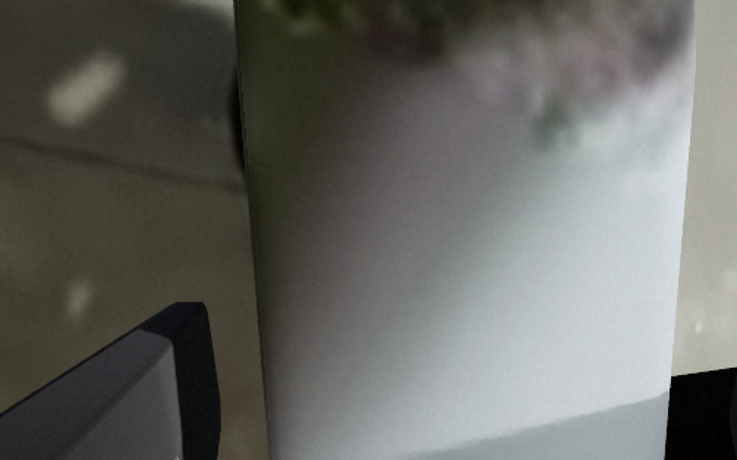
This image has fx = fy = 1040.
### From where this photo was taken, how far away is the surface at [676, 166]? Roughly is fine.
7 centimeters

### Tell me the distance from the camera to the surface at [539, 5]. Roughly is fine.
7 centimeters

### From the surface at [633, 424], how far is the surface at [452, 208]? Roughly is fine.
2 centimeters

